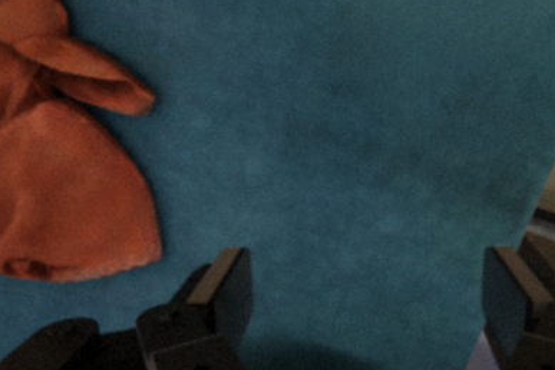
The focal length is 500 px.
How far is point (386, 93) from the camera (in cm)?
31.5
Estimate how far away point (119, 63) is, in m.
0.309
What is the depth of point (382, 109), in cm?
31.8
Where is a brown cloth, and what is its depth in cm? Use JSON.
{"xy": [102, 224], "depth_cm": 32.2}
